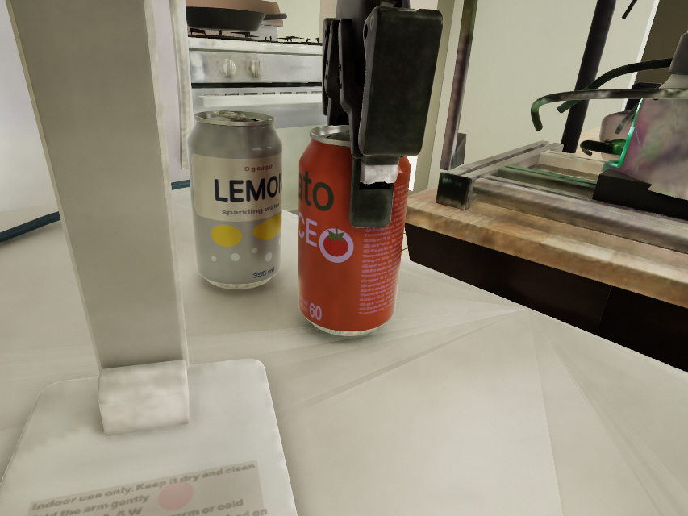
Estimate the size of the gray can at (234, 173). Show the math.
Actual size ≈ 12.6 cm
Endpoints: (234, 111), (234, 289)
Size in the image = 289 - 111 = 178 px
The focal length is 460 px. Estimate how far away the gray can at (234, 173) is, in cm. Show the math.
Distance = focal length · actual size / size in the image = 460 · 12.6 / 178 = 32.6 cm
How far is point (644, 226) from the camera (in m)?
0.44
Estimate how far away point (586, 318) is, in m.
0.48
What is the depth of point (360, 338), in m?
0.29
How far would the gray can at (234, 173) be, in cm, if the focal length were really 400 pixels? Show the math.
Distance = focal length · actual size / size in the image = 400 · 12.6 / 178 = 28.3 cm
